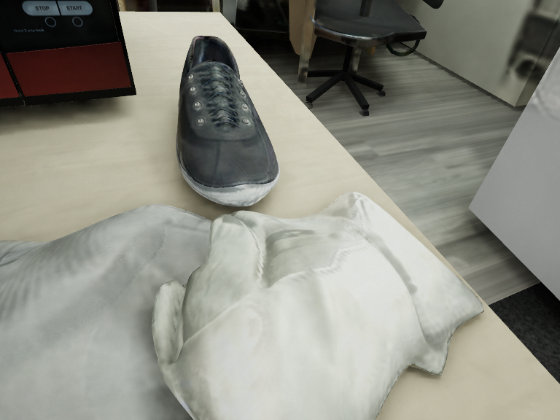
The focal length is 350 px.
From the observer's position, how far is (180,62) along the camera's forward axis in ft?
1.716

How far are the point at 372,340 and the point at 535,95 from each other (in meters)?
1.386

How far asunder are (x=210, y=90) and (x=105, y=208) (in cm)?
13.0

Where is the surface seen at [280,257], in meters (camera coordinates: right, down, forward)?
(0.000, 0.025, 0.187)

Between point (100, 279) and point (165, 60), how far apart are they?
1.411 feet

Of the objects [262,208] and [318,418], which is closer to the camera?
[318,418]

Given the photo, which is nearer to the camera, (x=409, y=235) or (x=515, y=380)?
(x=515, y=380)

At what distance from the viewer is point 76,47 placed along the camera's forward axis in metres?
0.332

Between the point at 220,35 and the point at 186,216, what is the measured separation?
1.575 ft

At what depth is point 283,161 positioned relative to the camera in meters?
0.355

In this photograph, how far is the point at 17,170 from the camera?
0.313 metres

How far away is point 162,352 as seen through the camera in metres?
0.166

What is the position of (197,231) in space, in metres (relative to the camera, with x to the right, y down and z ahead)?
(-0.061, 0.016, 0.264)

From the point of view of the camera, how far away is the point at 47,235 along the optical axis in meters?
0.262

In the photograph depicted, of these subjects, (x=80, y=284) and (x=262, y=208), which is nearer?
(x=80, y=284)

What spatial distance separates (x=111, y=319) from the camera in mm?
183

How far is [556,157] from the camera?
3.732 feet
